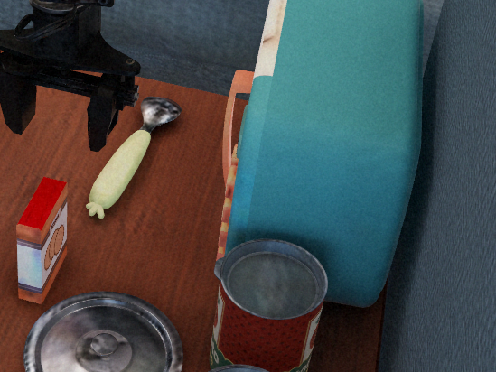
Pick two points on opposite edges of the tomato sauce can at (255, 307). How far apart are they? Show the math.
Physical span ≈ 6.2 cm
Opposite edges: (217, 298), (318, 322)
Span in pixels = sqrt((318 - 217)^2 + (322 - 298)^2) = 104 px
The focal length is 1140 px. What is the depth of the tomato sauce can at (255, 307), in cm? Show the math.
Distance from the camera = focal length * physical span / span in pixels = 1140 * 6.2 / 104 = 68.0 cm
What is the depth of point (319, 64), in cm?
73.4
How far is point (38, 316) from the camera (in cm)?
74.9
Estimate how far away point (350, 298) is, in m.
0.749
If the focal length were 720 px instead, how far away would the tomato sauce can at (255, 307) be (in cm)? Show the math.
Distance from the camera = focal length * physical span / span in pixels = 720 * 6.2 / 104 = 42.9 cm
